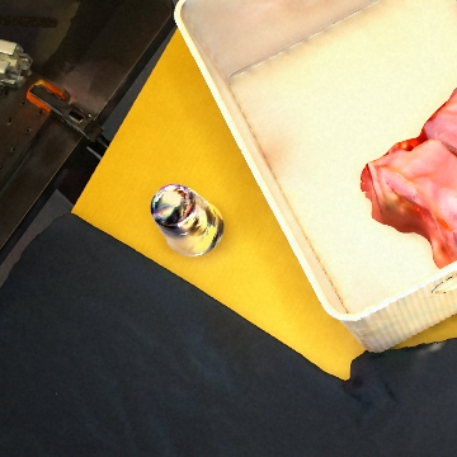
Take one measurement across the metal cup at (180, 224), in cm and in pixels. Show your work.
True size: about 5.8 cm
Opposite edges: (165, 239), (205, 200)
Size in the image = sqrt((205 - 165)^2 + (239 - 200)^2) = 56 px
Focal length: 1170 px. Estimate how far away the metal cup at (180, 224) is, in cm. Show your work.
Depth = focal length * true size / size in the image = 1170 * 5.8 / 56 = 121.2 cm
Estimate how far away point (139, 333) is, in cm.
120.6
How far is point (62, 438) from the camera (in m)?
1.18
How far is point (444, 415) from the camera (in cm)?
113.1
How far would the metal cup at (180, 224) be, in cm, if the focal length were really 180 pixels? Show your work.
Depth = focal length * true size / size in the image = 180 * 5.8 / 56 = 18.6 cm
